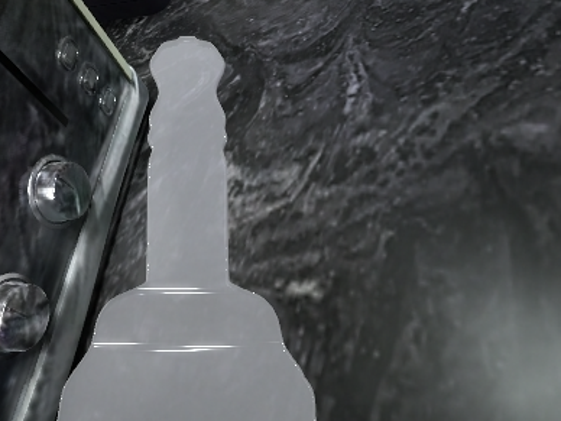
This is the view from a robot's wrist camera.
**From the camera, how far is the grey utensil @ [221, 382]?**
~10.6 cm

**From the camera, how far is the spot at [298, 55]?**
~27.0 cm

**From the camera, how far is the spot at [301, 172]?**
~22.9 cm

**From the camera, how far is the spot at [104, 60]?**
~22.6 cm

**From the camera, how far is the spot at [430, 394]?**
~17.3 cm

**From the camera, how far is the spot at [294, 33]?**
~28.0 cm

